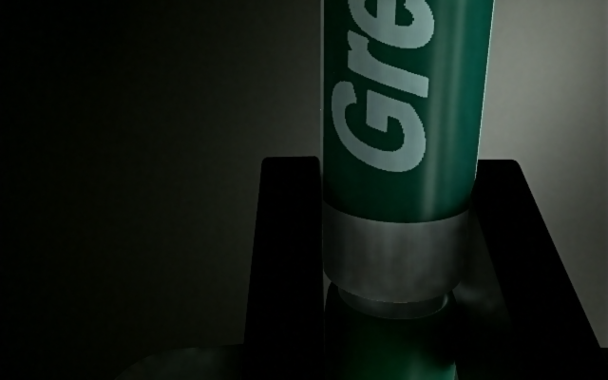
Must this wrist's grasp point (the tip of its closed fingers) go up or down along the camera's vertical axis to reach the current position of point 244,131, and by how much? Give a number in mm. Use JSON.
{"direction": "up", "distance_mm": 18}

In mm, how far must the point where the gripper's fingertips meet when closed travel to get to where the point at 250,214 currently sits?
94

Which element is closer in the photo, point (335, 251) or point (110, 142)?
point (335, 251)

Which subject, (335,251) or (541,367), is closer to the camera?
(541,367)

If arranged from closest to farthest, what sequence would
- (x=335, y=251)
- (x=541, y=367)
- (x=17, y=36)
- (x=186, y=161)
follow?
1. (x=541, y=367)
2. (x=335, y=251)
3. (x=17, y=36)
4. (x=186, y=161)

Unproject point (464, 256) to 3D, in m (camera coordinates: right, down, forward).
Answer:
(0.018, 0.007, 0.073)

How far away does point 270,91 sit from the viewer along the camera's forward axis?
156mm

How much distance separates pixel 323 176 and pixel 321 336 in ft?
0.074

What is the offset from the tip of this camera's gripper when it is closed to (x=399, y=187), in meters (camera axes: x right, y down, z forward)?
(0.000, -0.004, -0.017)

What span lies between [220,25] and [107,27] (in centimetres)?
2.5

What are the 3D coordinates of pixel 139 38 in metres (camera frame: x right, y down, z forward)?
(-0.037, -0.034, 0.146)

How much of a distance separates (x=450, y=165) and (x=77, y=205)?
124 mm

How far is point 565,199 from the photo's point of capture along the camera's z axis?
18.4cm

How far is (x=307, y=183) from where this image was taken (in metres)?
0.070

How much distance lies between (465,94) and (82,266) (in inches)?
5.44

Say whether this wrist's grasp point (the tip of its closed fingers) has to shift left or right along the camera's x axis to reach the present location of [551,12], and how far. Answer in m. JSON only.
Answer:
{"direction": "right", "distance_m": 0.049}

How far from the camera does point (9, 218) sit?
0.542 ft

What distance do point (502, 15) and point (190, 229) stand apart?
0.313ft

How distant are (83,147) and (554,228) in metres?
0.132

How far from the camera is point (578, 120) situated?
17.1 cm

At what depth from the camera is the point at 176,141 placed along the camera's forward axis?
160 millimetres

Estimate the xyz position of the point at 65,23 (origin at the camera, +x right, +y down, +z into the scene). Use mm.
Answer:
(-53, -37, 142)

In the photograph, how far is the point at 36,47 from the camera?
0.473 feet

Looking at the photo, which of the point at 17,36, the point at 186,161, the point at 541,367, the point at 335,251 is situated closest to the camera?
the point at 541,367

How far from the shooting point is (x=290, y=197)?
68 mm

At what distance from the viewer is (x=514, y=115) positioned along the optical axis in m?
0.168
